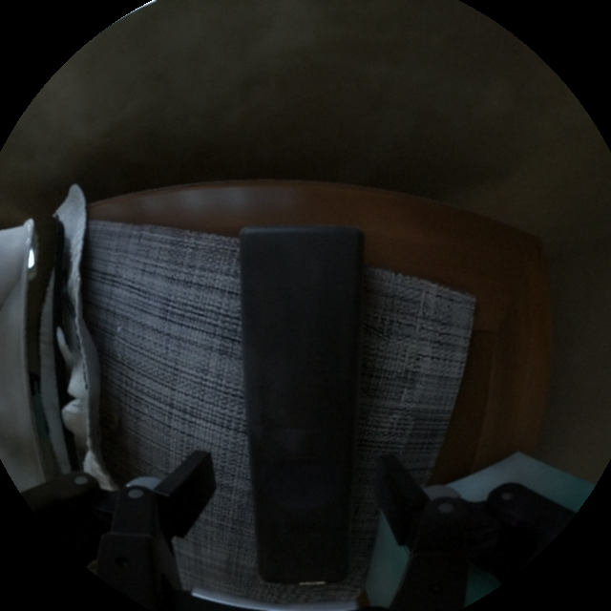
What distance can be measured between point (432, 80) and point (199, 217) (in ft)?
0.58

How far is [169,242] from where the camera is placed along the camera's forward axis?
0.11m

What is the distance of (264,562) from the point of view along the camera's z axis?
0.07 metres

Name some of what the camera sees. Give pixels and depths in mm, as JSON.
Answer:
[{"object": "dark gray remote control", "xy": [308, 498], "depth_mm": 75}]

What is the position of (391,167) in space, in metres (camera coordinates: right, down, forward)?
(0.085, -0.135, 0.192)

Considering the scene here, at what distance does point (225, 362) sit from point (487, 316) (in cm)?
15.0

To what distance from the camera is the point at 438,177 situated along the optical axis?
0.19m

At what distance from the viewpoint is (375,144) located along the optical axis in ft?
0.54

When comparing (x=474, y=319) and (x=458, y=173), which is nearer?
(x=474, y=319)

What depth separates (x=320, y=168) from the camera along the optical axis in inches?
8.25

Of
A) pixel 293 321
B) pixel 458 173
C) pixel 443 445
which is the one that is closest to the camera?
pixel 293 321

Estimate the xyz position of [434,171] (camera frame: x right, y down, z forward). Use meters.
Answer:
(0.128, -0.133, 0.183)

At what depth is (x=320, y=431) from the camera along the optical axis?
0.259 feet

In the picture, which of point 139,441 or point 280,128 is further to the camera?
point 280,128

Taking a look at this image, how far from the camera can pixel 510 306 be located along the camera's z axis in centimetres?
11.3

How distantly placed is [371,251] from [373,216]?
2.1 cm

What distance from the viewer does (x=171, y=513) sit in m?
0.04

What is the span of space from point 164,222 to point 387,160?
0.20 meters
